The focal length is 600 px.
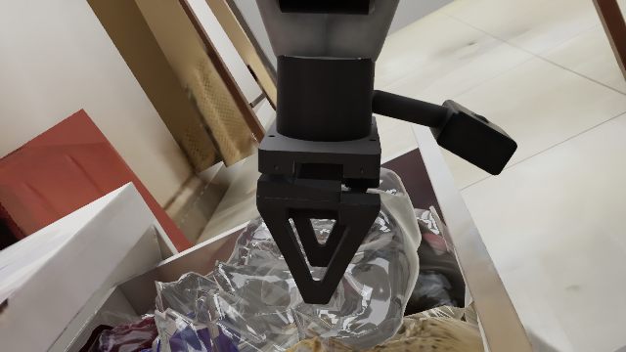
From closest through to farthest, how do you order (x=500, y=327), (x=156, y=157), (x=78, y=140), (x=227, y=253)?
(x=500, y=327) < (x=227, y=253) < (x=78, y=140) < (x=156, y=157)

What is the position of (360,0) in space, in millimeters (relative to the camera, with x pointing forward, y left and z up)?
(291, -23, 85)

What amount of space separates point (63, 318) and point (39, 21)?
1436mm

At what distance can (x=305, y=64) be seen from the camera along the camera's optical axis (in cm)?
32.3

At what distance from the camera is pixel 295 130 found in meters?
0.34

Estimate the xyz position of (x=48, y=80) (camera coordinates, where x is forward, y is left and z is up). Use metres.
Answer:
(1.660, 0.726, 0.262)

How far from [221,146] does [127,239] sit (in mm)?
1249

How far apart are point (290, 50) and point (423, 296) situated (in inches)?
11.15

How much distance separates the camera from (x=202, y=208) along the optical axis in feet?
7.19

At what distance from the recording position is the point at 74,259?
63.1 centimetres

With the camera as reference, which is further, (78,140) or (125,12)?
(125,12)

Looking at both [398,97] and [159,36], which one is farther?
[159,36]

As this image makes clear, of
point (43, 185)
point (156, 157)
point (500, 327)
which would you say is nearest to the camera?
point (500, 327)

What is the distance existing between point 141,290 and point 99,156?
908mm

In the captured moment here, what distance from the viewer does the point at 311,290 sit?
360 mm

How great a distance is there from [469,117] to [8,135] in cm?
132.9

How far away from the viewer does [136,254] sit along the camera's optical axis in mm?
832

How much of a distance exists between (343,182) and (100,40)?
6.209 ft

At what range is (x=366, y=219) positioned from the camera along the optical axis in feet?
1.07

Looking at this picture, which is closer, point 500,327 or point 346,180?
point 500,327

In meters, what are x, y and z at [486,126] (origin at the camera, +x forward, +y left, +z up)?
(0.335, -0.096, 0.027)

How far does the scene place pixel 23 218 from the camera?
1.25m

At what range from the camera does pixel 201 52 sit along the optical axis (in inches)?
75.59
